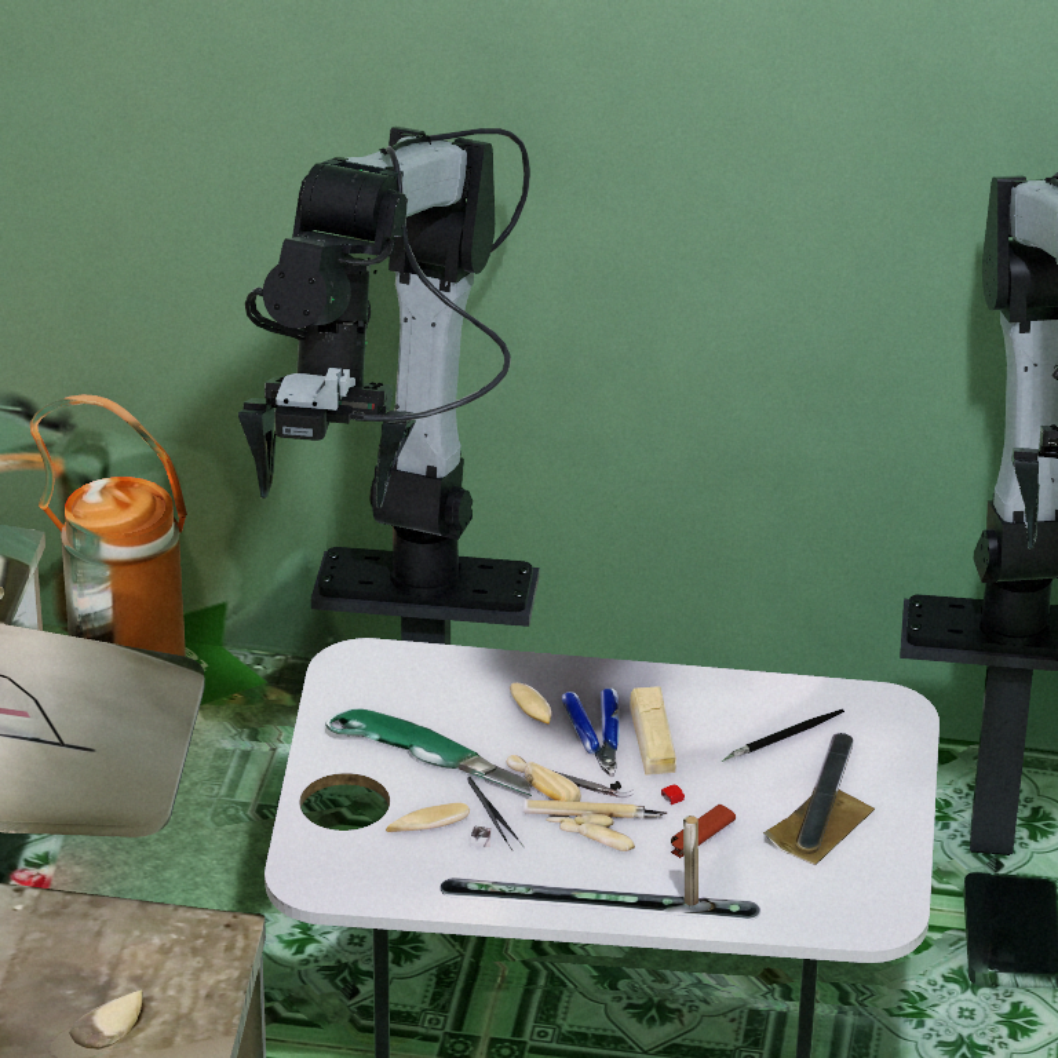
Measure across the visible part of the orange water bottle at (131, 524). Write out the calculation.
True size ~ 12.1 cm
Opposite edges: (62, 533), (184, 519)
Apparent size = sqrt((184 - 62)**2 + (533 - 519)**2) = 123 px
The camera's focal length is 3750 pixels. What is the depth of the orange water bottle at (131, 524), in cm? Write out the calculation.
Distance = focal length * true size / apparent size = 3750 * 12.1 / 123 = 368.9 cm
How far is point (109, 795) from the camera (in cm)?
337.1
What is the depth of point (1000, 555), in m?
3.430
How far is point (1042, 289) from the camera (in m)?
3.335
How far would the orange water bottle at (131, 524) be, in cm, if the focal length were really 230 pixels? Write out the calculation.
Distance = focal length * true size / apparent size = 230 * 12.1 / 123 = 22.6 cm
